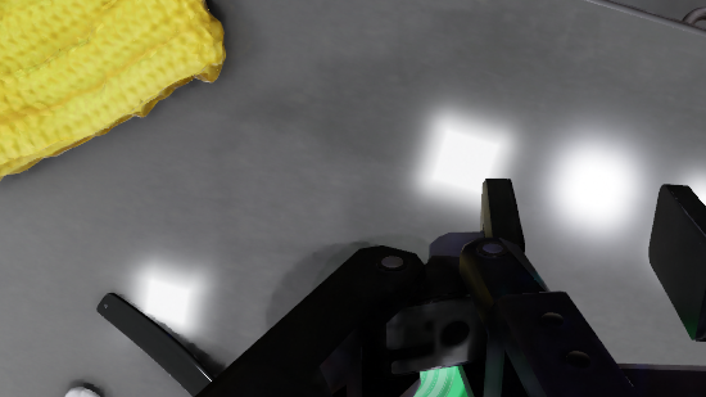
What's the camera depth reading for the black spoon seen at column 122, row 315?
422 mm
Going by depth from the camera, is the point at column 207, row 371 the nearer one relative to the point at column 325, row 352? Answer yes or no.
no
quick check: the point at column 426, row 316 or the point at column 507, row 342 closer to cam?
the point at column 507, row 342
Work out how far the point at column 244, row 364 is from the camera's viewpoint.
95 mm
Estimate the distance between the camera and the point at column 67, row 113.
363 mm
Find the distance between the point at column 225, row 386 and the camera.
91 mm
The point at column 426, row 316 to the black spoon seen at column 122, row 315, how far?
342 mm
